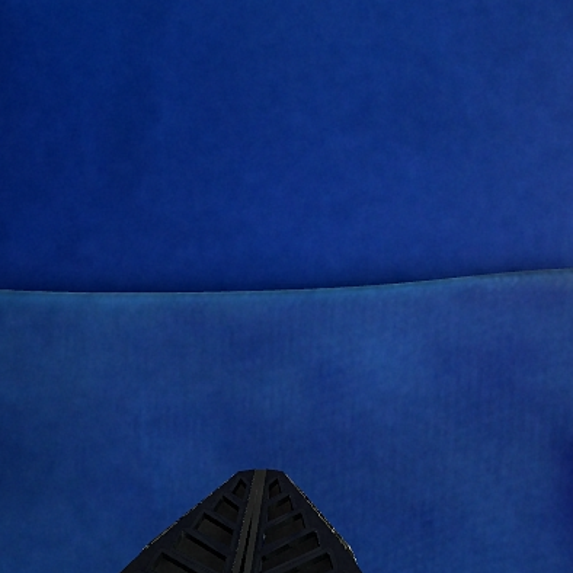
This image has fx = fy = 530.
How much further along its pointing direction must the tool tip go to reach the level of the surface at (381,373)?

4.6 centimetres

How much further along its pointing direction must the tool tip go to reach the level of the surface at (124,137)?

7.4 centimetres

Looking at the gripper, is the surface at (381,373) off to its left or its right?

right

